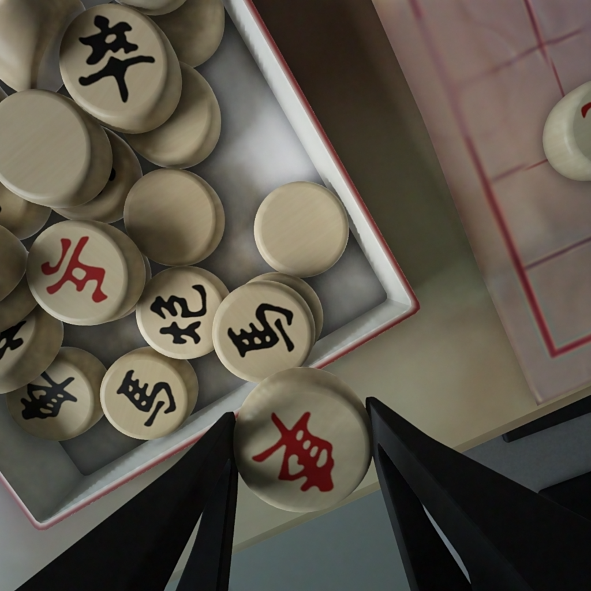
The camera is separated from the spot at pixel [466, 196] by 6.6 inches.
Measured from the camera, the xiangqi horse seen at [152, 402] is 6.3 inches away.
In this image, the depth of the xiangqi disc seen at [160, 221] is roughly 5.9 inches.
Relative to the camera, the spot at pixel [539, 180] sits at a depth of 6.7 inches.
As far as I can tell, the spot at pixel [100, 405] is 6.4 inches from the camera.
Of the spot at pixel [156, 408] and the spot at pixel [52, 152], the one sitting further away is the spot at pixel [156, 408].
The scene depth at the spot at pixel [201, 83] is 5.7 inches.
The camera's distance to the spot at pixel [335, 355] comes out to 5.6 inches.
